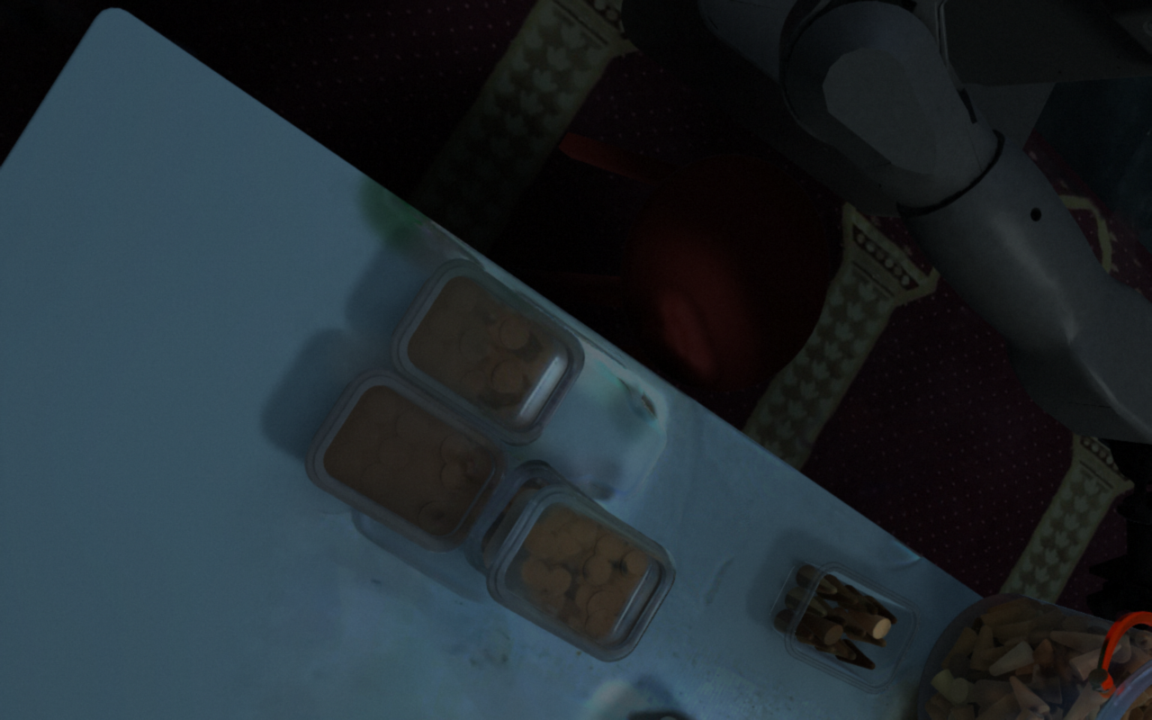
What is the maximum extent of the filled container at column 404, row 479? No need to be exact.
5in
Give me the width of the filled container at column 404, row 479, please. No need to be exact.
3in
